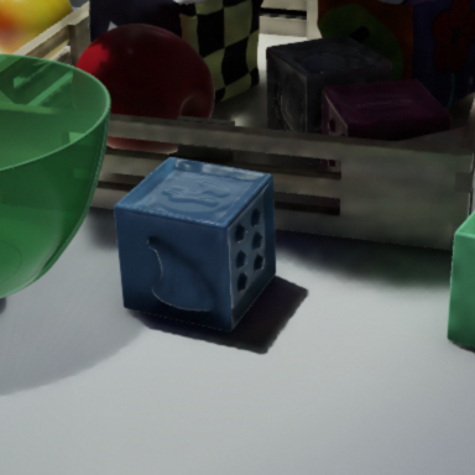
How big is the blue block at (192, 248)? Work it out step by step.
Physical span ~ 7.4 cm
Opposite edges: (181, 320), (207, 163)
Span in pixels = sqrt((207 - 181)**2 + (320 - 163)**2) = 159 px
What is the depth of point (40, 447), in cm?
41.0
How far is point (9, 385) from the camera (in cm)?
44.4
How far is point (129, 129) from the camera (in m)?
0.55
